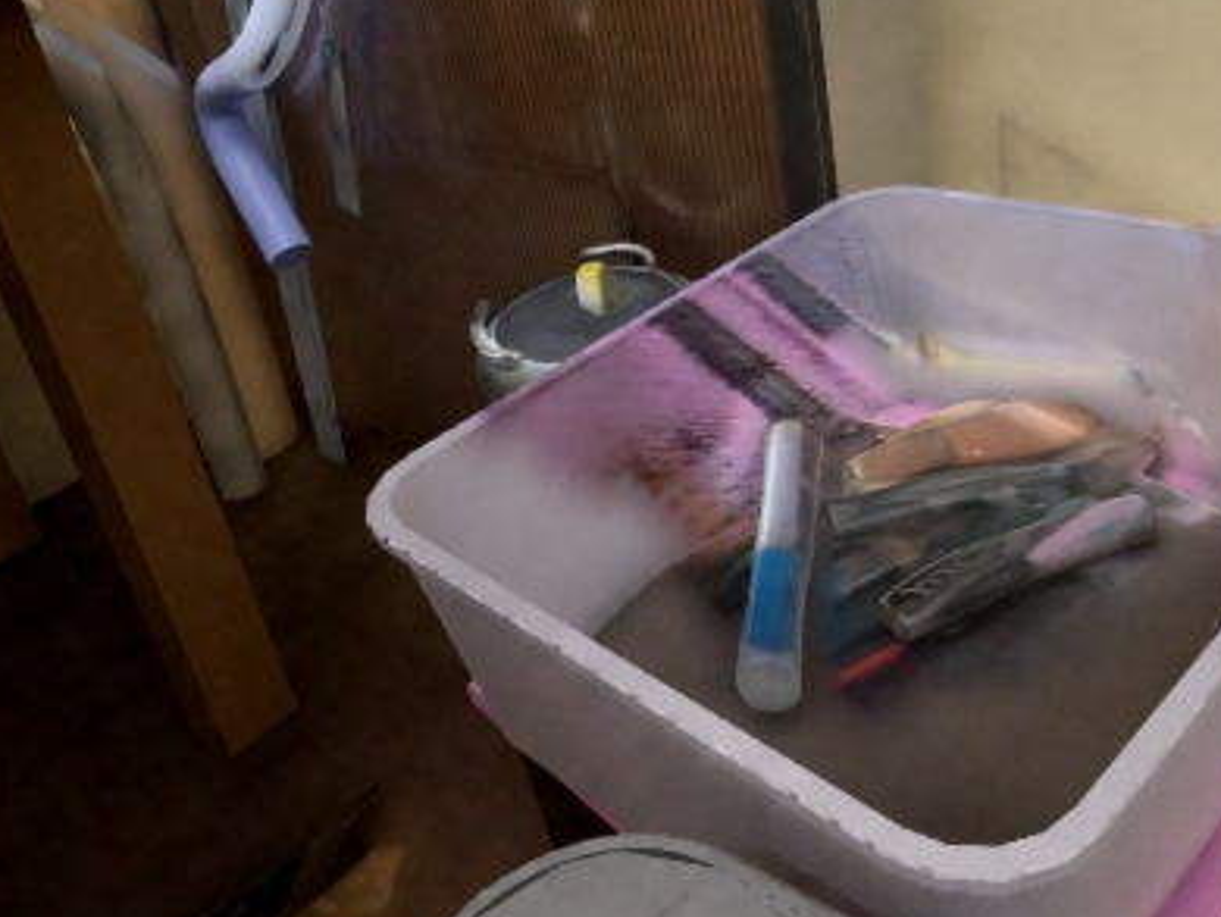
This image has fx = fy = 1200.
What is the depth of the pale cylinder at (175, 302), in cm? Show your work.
Physical size: about 34.9 cm
Opposite edges: (68, 31), (252, 493)
Size in pixels = sqrt((252 - 68)^2 + (493 - 31)^2) = 497 px
Distance from the camera = focal length * physical size / size in pixels = 1200 * 34.9 / 497 = 84.3 cm
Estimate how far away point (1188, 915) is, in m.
0.346
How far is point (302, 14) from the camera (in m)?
0.728
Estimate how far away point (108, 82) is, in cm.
81.6
